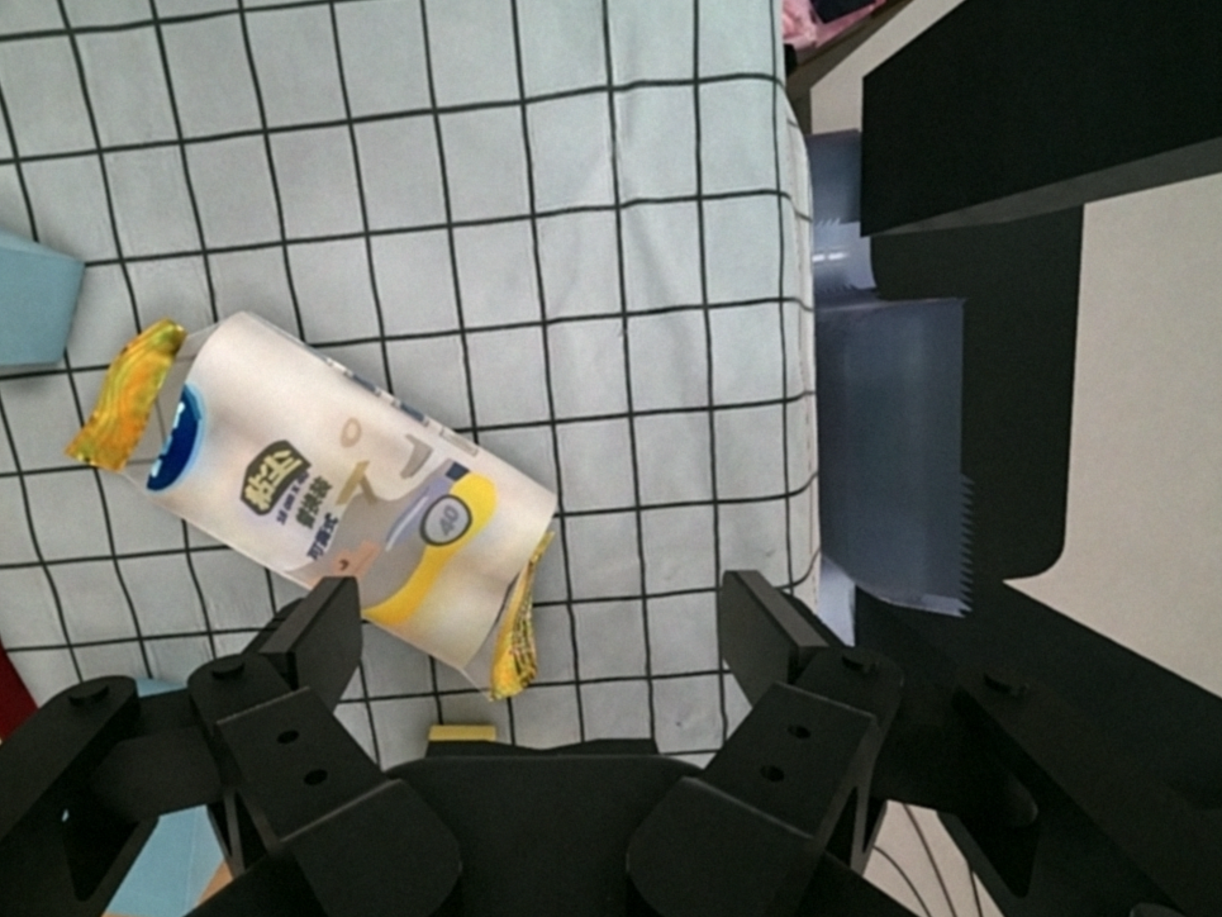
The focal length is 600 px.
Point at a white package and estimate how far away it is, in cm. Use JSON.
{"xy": [434, 528], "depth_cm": 25.5}
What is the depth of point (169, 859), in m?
0.264
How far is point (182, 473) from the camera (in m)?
0.250
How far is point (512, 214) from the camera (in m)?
0.272
